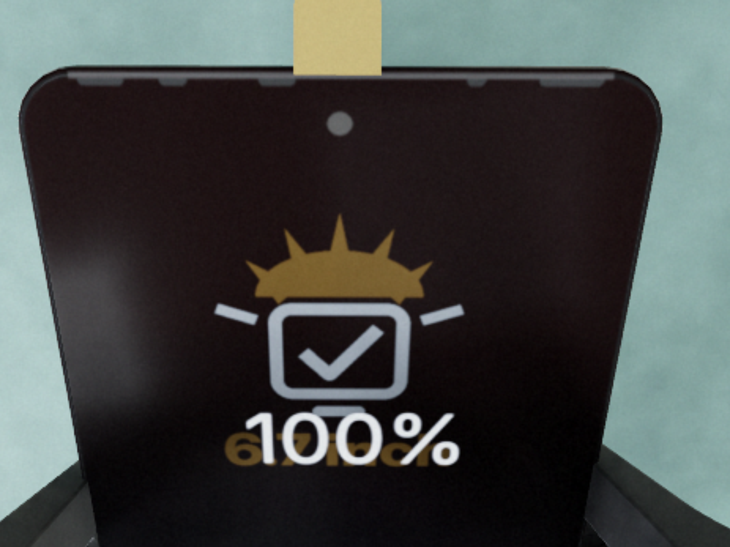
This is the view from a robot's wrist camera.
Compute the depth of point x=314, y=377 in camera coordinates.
11.7 centimeters
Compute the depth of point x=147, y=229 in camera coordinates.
10.6 centimeters
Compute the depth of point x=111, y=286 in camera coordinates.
10.9 centimeters
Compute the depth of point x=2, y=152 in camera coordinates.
20.9 centimeters
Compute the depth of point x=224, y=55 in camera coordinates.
19.5 centimeters
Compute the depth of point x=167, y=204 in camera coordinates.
10.4 centimeters
